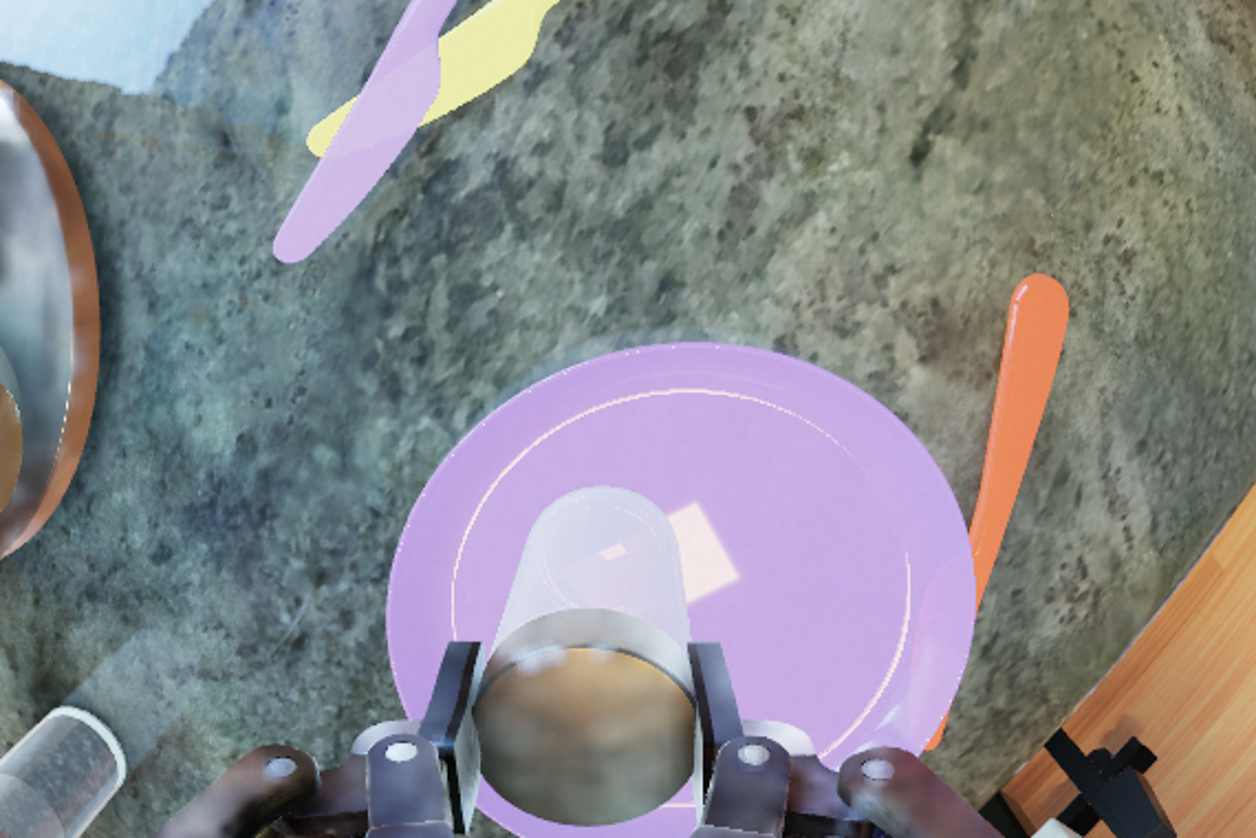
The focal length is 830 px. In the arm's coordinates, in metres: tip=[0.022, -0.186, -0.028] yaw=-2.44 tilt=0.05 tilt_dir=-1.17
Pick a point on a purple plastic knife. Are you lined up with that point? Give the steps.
Purple plastic knife: pixel (404, 98)
Where the gripper would land: (593, 564)
Gap right in the picture: about -0.055 m
Gap up in the picture: about 0.133 m
Picture right, in the arm's axes = (cos(yaw), sin(yaw)) = (cos(-2.44), sin(-2.44)) = (-0.764, -0.645)
Picture up, in the arm's axes = (-sin(yaw), cos(yaw)) = (0.645, -0.764)
Move = gap right * picture right + gap up * picture up = -0.055 * (-0.764, -0.645) + 0.133 * (0.645, -0.764) = (0.128, -0.066) m
Target = tip + move = (0.022, -0.186) + (0.128, -0.066) = (0.150, -0.252) m
Distance to move = sqrt(0.128^2 + (-0.066)^2) = 0.144 m
Lined up (within 0.02 m)? 0.144 >= 0.02, so no
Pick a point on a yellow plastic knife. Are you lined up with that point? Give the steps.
Yellow plastic knife: pixel (479, 60)
Where the gripper would land: (593, 564)
Gap right in the picture: about -0.034 m
Gap up in the picture: about 0.144 m
Picture right, in the arm's axes = (cos(yaw), sin(yaw)) = (cos(-2.44), sin(-2.44)) = (-0.764, -0.645)
Picture up, in the arm's axes = (-sin(yaw), cos(yaw)) = (0.645, -0.764)
Move = gap right * picture right + gap up * picture up = -0.034 * (-0.764, -0.645) + 0.144 * (0.645, -0.764) = (0.119, -0.088) m
Target = tip + move = (0.022, -0.186) + (0.119, -0.088) = (0.141, -0.274) m
Distance to move = sqrt(0.119^2 + (-0.088)^2) = 0.148 m
Lined up (within 0.02 m)? 0.148 >= 0.02, so no
